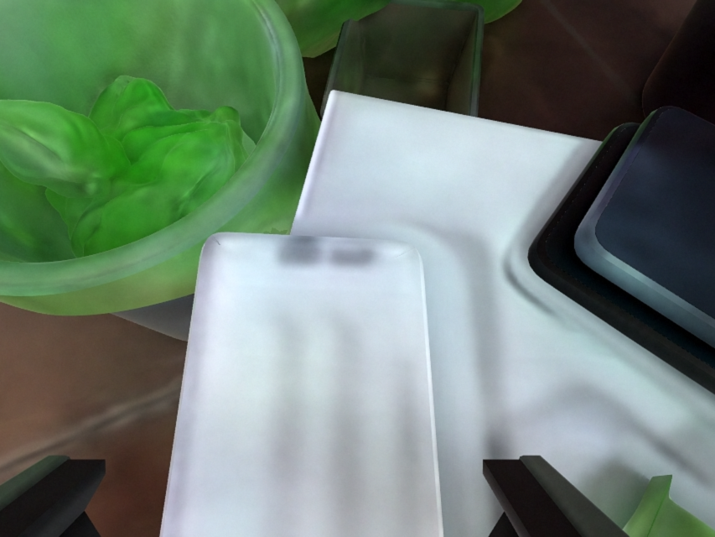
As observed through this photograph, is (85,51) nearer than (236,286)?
No

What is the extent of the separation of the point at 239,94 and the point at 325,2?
0.494ft

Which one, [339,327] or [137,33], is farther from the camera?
[137,33]

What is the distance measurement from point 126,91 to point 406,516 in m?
0.378

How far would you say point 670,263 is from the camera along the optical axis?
139mm

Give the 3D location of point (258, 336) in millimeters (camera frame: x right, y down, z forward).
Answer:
(-25, 17, 113)

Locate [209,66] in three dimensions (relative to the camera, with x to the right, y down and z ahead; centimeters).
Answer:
(-12.6, -17.1, 37.7)

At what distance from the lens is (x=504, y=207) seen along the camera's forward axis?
16.8cm

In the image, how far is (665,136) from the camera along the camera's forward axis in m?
0.158

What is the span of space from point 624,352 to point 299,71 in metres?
0.230

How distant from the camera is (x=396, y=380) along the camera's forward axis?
0.372ft

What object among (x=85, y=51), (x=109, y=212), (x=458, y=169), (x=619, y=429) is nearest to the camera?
(x=619, y=429)

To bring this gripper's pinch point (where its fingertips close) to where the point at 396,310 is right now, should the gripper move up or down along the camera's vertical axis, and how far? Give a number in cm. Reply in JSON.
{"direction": "up", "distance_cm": 3.7}

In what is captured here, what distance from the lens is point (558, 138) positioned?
0.598 ft

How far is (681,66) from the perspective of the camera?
0.530 m

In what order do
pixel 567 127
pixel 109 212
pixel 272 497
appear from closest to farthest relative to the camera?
pixel 272 497 < pixel 109 212 < pixel 567 127

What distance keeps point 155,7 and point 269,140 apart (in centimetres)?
19.0

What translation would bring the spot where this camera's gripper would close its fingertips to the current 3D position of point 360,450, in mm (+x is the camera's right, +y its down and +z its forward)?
(14, -5, 2)

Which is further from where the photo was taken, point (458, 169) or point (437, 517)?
point (458, 169)

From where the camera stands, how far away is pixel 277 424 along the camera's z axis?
0.106 m

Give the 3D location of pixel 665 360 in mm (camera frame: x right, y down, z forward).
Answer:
(99, 30, 146)

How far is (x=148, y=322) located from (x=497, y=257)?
305 millimetres

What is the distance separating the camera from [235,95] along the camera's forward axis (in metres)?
0.398

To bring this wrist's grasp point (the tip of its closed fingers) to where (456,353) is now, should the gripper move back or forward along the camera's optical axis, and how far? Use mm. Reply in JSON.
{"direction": "forward", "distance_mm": 41}

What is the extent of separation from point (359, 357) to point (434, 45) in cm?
56.1

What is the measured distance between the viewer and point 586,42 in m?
0.670

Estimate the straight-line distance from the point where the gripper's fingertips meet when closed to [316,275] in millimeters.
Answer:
49
